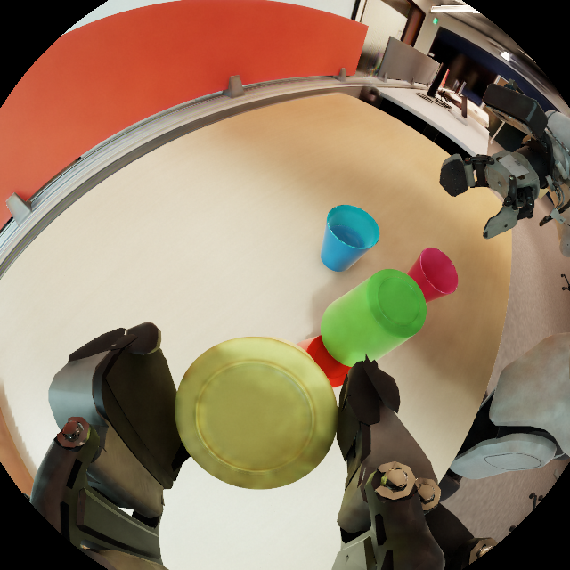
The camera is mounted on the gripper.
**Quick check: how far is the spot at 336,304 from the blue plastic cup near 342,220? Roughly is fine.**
17 cm

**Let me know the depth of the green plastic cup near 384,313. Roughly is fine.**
14 cm

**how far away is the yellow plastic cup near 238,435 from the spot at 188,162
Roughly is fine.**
52 cm

